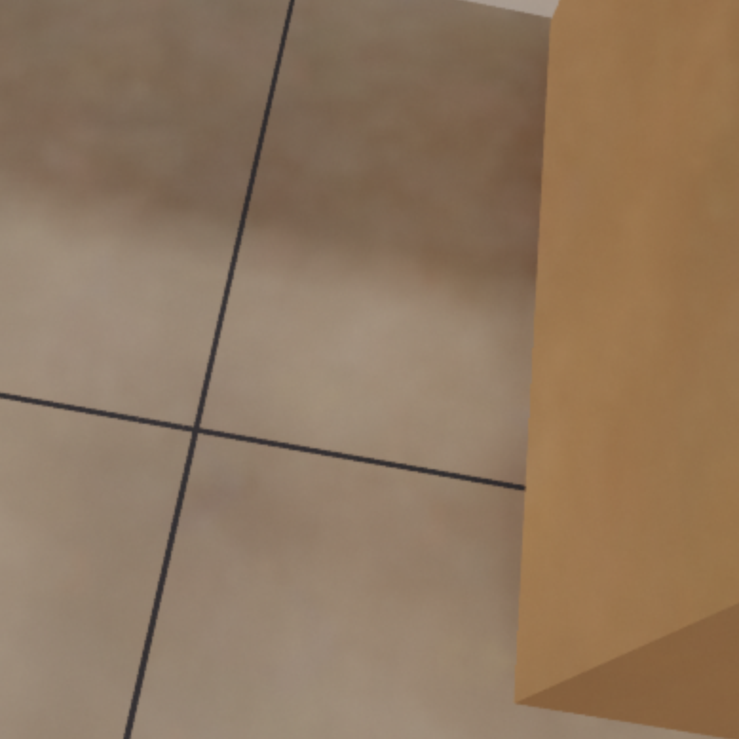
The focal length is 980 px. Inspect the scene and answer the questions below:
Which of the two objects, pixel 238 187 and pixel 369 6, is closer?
pixel 238 187

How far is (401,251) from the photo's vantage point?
936 mm

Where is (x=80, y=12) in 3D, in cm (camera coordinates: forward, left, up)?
(100.3, 30.0, 37.1)

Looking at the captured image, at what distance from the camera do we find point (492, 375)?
89.3 centimetres

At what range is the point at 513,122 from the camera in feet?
3.369

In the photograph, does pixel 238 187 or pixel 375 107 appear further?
pixel 375 107

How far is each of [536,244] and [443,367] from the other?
172 mm

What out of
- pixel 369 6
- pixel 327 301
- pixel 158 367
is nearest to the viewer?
pixel 158 367

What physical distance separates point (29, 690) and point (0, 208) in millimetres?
430

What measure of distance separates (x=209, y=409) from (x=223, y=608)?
169 mm

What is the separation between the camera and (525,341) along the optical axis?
0.914 metres

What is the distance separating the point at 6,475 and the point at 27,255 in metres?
0.208

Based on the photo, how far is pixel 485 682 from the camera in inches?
30.49

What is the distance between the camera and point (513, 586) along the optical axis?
81.2 centimetres

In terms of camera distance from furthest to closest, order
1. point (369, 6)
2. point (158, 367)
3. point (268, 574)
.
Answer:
point (369, 6) → point (158, 367) → point (268, 574)

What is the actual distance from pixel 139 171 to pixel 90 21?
196mm

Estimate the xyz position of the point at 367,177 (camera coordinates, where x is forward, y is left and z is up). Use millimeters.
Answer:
(968, 2, 190)

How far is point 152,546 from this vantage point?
77.9cm

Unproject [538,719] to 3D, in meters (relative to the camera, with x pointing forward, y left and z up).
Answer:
(0.769, -0.131, -0.271)

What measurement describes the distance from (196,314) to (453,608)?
338 millimetres

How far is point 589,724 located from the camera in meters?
0.773

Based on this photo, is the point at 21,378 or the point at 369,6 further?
the point at 369,6

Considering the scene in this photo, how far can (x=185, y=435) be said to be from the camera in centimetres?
82.3
